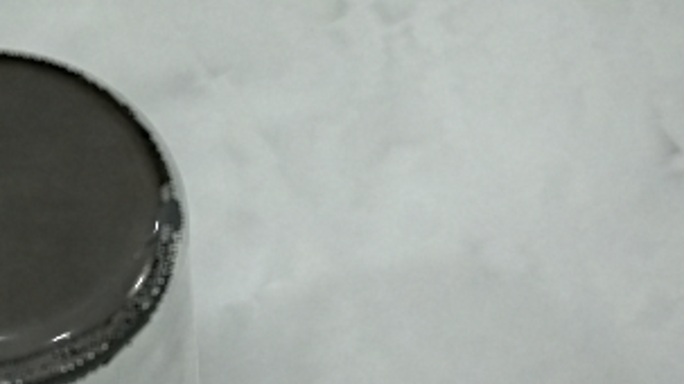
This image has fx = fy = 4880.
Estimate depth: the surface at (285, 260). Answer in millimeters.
551

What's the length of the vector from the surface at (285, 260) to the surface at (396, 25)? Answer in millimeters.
36

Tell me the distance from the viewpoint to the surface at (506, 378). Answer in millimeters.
543

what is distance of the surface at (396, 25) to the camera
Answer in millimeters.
570

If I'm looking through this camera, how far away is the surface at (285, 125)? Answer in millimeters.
562

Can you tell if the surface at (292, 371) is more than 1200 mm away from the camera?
No.

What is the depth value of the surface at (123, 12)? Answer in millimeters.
570

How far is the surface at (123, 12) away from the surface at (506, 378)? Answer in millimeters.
66

